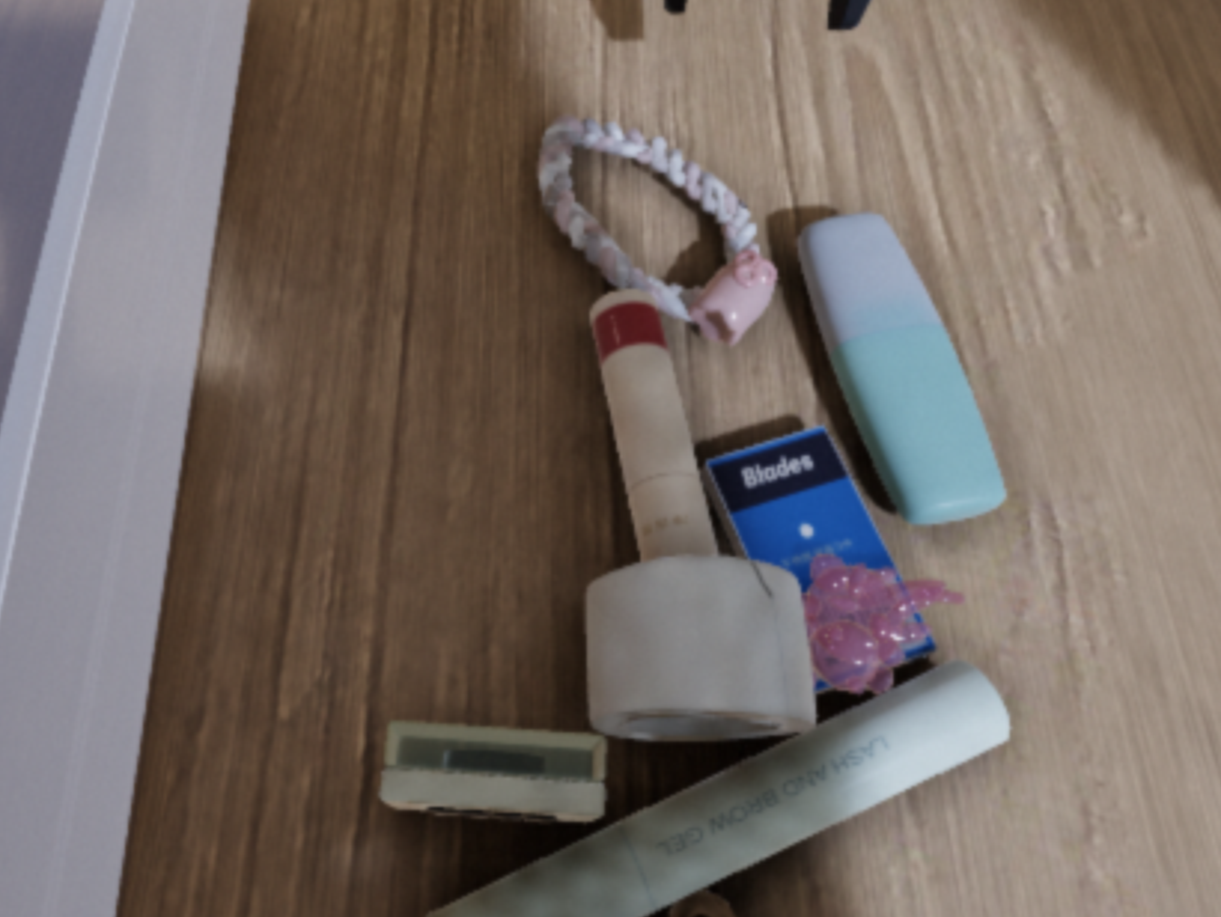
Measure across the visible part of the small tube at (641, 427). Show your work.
Actual size ≈ 1.5 cm
Edges: (614, 433), (684, 419)
Size in the image = √((684 - 614)² + (433 - 419)²) = 71 px
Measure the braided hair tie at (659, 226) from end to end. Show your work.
Actual size ≈ 7.0 cm
Edges: (542, 139), (765, 306)
Size in the image = √((765 - 542)² + (306 - 139)²) = 279 px
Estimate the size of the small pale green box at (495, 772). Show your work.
Actual size ≈ 3.7 cm
Edges: (384, 765), (601, 780)
Size in the image = √((601 - 384)² + (780 - 765)²) = 218 px
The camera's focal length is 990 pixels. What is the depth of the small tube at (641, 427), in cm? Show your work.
Distance from the camera = focal length · actual size / size in the image = 990 · 1.5 / 71 = 20.9 cm
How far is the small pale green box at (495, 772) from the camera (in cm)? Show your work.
Distance from the camera = focal length · actual size / size in the image = 990 · 3.7 / 218 = 16.8 cm
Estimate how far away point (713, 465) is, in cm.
21.2
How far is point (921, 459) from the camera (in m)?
0.20
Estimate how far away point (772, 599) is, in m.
0.17
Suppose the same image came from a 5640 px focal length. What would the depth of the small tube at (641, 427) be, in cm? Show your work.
Distance from the camera = focal length · actual size / size in the image = 5640 · 1.5 / 71 = 119.2 cm
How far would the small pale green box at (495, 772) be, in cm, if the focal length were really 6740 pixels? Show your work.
Distance from the camera = focal length · actual size / size in the image = 6740 · 3.7 / 218 = 114.4 cm
